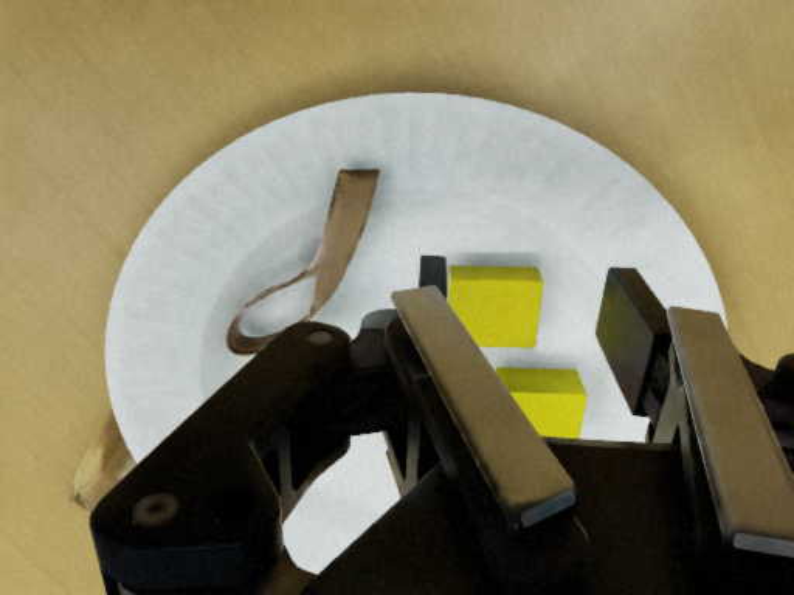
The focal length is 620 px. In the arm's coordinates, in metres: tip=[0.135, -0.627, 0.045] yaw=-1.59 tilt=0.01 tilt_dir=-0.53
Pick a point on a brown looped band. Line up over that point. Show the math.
Brown looped band: at (332, 264)
Spot straight below the gripper: (499, 227)
Error right in the picture ≈ -0.057 m
Error up in the picture ≈ -0.012 m
Picture right, in the arm's axes = (cos(yaw), sin(yaw)) = (cos(-1.59), sin(-1.59)) = (-0.019, -1.000)
Picture up, in the arm's axes = (-sin(yaw), cos(yaw)) = (1.000, -0.019)
Move = error right × picture right + error up × picture up = -0.057 × (-0.019, -1.000) + (-0.012) × (1.000, -0.019) = (-0.011, 0.057) m
Target = tip + move = (0.135, -0.627) + (-0.011, 0.057) = (0.124, -0.570) m
Length of the move = √((-0.011)² + 0.057²) = 0.058 m
Lined up before the move (within 0.02 m)? 0.058 ≥ 0.02, so no
